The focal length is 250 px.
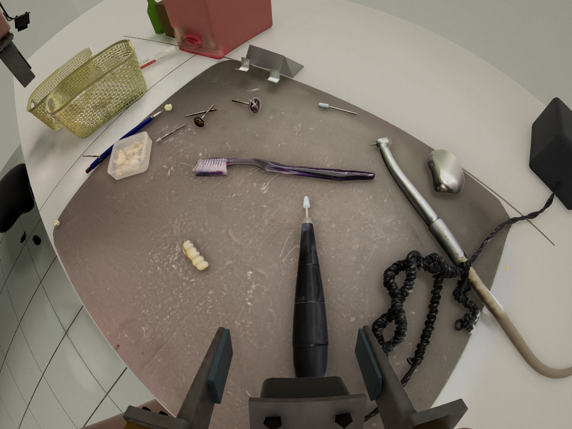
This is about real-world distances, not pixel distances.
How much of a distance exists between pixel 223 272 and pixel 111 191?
190 millimetres

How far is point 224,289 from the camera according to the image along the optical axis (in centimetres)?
21.9

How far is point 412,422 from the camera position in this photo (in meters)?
0.06

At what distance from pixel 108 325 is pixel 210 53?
428 millimetres

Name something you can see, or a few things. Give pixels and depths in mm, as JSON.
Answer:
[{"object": "shiny silver rounded blob", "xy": [448, 163], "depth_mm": 235}, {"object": "black rotary handpiece", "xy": [306, 320], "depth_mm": 180}, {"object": "purple toothbrush", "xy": [318, 173], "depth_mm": 252}, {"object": "green plastic basket", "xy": [123, 105], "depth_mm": 325}]

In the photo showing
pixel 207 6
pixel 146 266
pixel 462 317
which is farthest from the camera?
pixel 207 6

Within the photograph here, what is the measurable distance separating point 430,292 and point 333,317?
0.320ft

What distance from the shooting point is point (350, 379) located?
0.596 ft

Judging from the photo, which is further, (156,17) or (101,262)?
(156,17)

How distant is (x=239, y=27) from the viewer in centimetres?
34.6

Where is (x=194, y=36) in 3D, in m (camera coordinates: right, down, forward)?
(-0.158, -0.306, 0.342)

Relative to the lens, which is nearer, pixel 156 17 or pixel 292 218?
pixel 292 218

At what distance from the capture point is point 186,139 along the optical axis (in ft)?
0.96

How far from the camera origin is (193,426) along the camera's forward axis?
0.236 feet

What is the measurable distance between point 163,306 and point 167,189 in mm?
129

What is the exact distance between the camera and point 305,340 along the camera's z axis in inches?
6.80

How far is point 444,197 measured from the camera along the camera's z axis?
245 mm

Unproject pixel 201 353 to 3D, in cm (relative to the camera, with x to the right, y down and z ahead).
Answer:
(-7.6, 12.5, 19.6)
